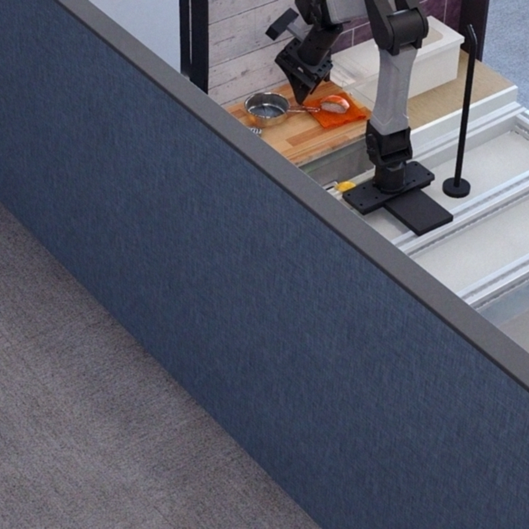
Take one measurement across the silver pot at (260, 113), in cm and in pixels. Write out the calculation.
Real span ≈ 16.3 cm
Opposite edges: (245, 109), (318, 109)
Span in the image = 318 − 245 = 73 px
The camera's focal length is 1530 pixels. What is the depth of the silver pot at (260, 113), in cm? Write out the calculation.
Depth = focal length × real span / span in the image = 1530 × 16.3 / 73 = 341.6 cm
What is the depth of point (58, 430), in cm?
338.1
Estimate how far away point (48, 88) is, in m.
3.464
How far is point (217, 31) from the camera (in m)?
3.230
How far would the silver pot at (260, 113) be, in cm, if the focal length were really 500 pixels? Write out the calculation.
Depth = focal length × real span / span in the image = 500 × 16.3 / 73 = 111.6 cm
